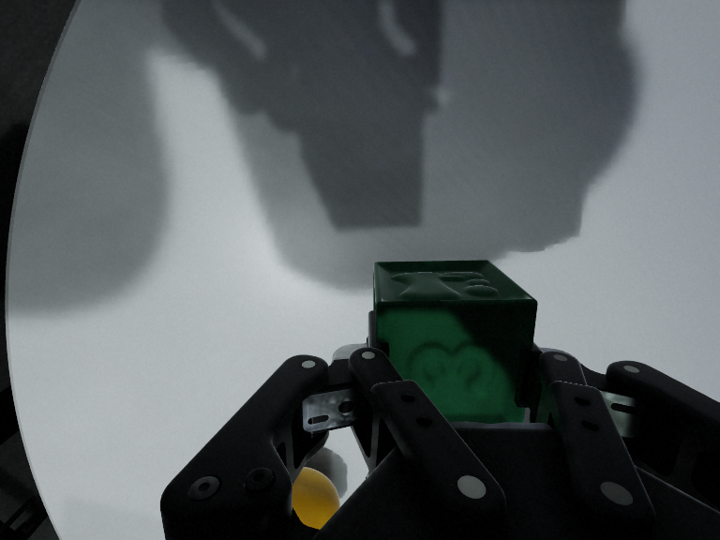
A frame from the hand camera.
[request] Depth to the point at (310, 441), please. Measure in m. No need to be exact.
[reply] 0.12
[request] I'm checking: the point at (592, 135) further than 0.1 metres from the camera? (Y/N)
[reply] Y
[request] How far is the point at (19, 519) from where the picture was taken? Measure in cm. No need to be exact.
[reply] 123
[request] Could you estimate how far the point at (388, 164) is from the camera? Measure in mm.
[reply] 234
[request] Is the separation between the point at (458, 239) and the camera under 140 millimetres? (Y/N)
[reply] N
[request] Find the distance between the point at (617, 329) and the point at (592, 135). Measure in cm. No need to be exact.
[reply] 13
